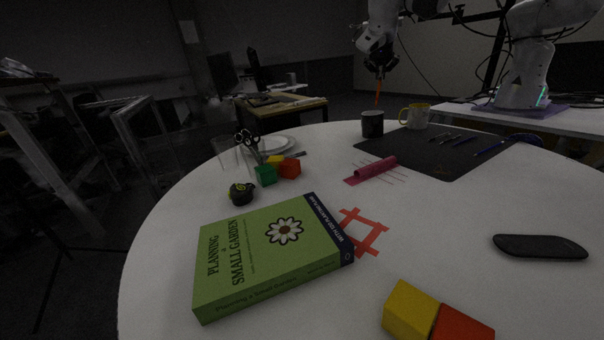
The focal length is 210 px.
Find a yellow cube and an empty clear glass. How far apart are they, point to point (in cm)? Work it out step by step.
Yellow cube: pixel (407, 310), depth ≈ 24.9 cm
Empty clear glass: pixel (228, 143), depth ≈ 68.8 cm
Difference in the image plane ≈ 44.6 cm
Depth difference = 68.8 - 24.9 = 43.9 cm
Distance = sqrt(difference in the image plane^2 + depth difference^2) = sqrt(44.6^2 + 43.9^2) = 62.6 cm
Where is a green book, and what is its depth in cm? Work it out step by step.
Position in the image: (252, 254)
Edge pixels: (194, 279), (335, 220)
Span in the image = sqrt((335 - 194)^2 + (279 - 220)^2) = 153 px
Real span ≈ 25.4 cm
Depth = focal length * real span / span in the image = 210 * 25.4 / 153 = 34.9 cm
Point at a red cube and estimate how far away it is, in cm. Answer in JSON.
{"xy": [290, 170], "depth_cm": 63.3}
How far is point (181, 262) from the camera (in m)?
0.412
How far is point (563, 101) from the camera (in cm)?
94.2
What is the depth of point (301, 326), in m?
0.290
